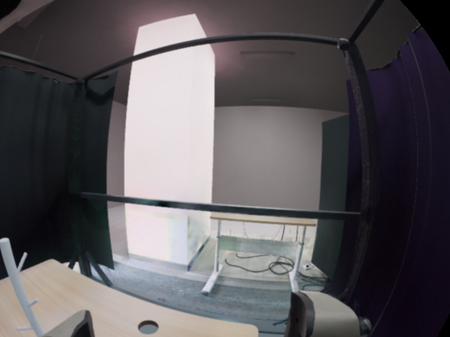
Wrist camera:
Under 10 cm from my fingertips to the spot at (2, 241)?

No

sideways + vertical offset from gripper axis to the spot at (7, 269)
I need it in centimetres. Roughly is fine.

30 to the left and 4 down

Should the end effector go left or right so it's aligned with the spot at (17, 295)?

left

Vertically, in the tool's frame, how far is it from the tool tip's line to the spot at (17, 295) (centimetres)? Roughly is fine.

9 down

